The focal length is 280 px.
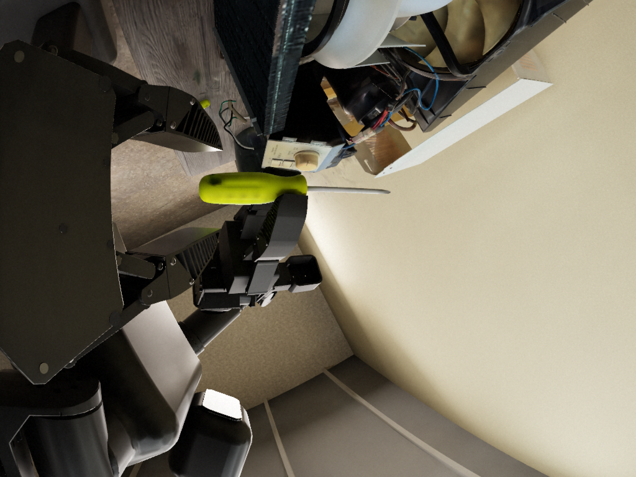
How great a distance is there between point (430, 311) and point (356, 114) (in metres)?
1.263

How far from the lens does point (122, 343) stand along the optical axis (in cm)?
23.2

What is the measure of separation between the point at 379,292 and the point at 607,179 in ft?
5.377

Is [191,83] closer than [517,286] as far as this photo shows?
Yes

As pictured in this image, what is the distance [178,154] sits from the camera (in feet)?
2.091

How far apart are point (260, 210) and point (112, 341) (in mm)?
218

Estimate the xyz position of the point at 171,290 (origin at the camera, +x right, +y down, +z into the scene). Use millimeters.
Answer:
(-71, 25, 120)

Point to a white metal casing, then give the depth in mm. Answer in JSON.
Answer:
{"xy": [387, 153], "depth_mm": 715}

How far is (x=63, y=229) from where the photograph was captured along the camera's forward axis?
0.048m

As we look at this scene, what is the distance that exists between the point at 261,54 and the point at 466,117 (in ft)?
1.296

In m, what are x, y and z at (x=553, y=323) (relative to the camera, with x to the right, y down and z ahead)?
(0.752, 0.271, 0.629)

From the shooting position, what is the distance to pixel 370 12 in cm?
14.4

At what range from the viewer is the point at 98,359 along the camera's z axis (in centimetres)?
20.1

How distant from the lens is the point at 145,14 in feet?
0.755

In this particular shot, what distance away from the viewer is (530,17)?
13.9 cm

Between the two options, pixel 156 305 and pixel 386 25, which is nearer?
pixel 386 25

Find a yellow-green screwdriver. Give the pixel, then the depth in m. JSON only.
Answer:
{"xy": [219, 189], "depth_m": 0.198}

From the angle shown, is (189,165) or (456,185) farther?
(456,185)

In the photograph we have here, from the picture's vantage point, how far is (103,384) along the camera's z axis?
0.196 metres
